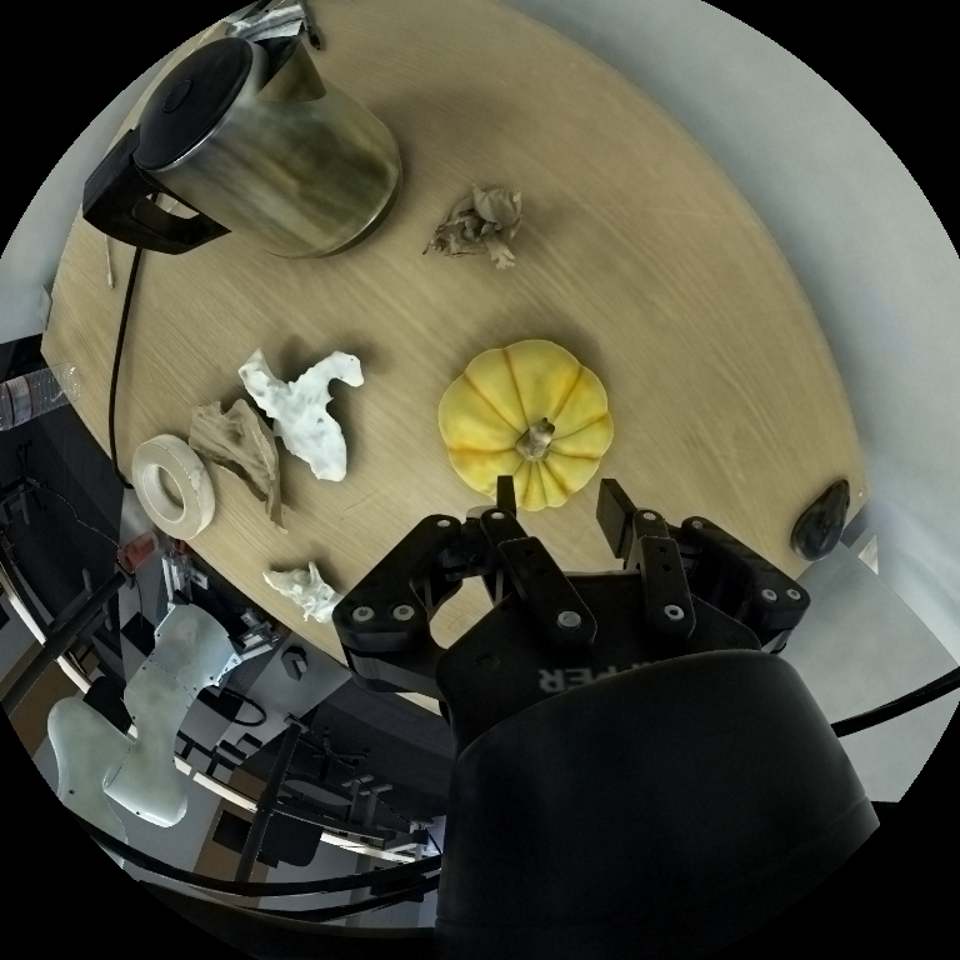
Operator: Before grasping the white crumpled sheet near (x=301, y=399), what lateral and vertical alignment move is needed?
Robot: 19.1 cm to the left, then 2.6 cm up.
Operator: tool tip to the large tape roll near (x=200, y=505), in tool frame
Robot: 35.2 cm to the left, then 8.0 cm down, then 11.7 cm forward.
Operator: Which is the closer one to the gripper tips, the yellow pumpkin or the brown paper near (x=256, y=460)?
Robot: The yellow pumpkin.
